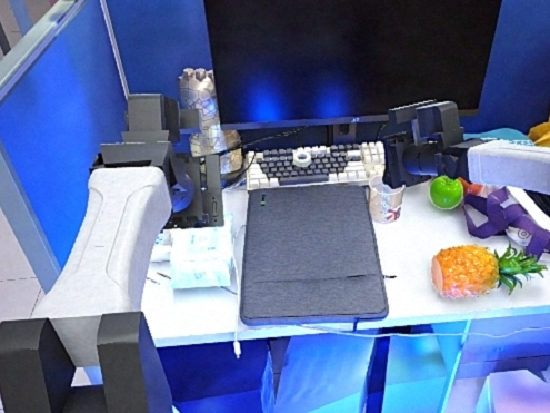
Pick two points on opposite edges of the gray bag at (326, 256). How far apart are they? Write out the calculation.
Real size ≈ 28.1 cm
Opposite edges: (243, 252), (379, 259)
Size in the image = √((379 − 243)² + (259 − 252)²) = 136 px
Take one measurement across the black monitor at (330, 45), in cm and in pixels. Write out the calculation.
Real size ≈ 60.6 cm
Opposite edges: (210, 46), (492, 45)
Size in the image = √((492 − 210)² + (46 − 45)²) = 282 px
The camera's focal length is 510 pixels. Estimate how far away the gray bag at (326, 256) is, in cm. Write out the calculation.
Distance from the camera = focal length × real size / size in the image = 510 × 28.1 / 136 = 105.4 cm
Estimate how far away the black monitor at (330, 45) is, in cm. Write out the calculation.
Distance from the camera = focal length × real size / size in the image = 510 × 60.6 / 282 = 109.6 cm
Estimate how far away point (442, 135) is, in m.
0.82
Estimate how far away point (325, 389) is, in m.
1.45
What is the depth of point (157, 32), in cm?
113.5
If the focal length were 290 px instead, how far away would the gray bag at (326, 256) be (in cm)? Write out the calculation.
Distance from the camera = focal length × real size / size in the image = 290 × 28.1 / 136 = 59.9 cm
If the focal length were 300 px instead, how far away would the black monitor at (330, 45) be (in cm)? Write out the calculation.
Distance from the camera = focal length × real size / size in the image = 300 × 60.6 / 282 = 64.5 cm
